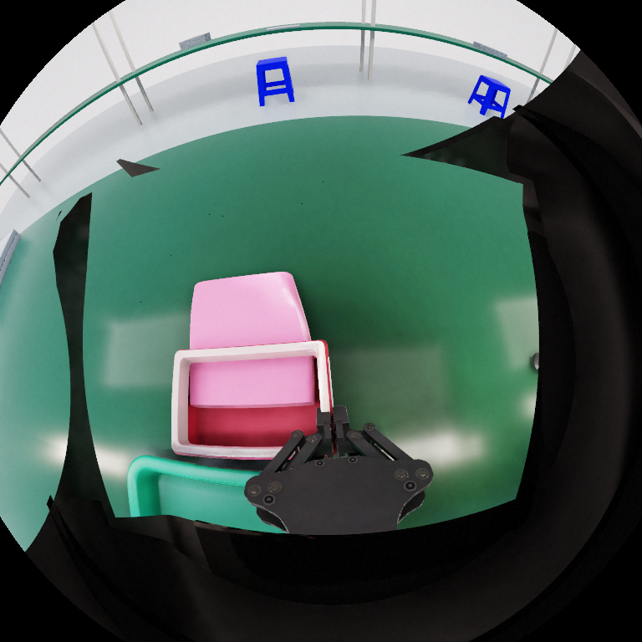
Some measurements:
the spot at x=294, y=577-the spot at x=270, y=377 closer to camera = spot at x=294, y=577
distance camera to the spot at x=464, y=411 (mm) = 200
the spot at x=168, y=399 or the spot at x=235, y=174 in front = spot at x=168, y=399
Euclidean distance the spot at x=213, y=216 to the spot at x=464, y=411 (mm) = 354
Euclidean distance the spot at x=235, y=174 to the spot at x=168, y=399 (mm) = 311
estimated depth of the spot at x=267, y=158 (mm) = 333
